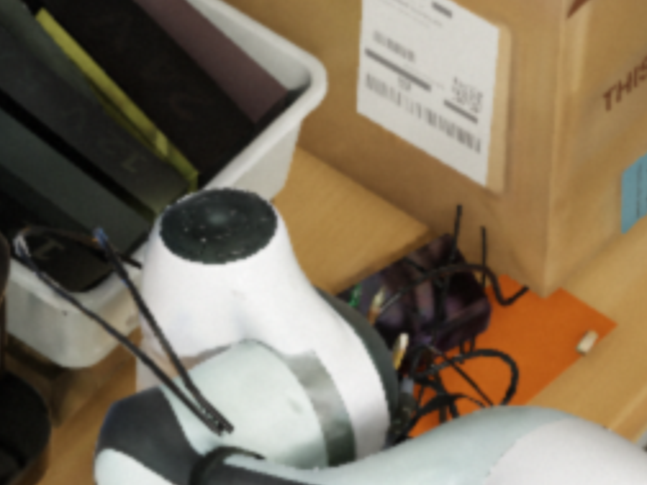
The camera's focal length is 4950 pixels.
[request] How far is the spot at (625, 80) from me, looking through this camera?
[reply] 3.29 m, roughly.
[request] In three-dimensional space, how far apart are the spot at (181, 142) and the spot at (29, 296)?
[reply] About 0.15 m apart.
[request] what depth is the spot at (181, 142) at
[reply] 3.26 m, roughly.
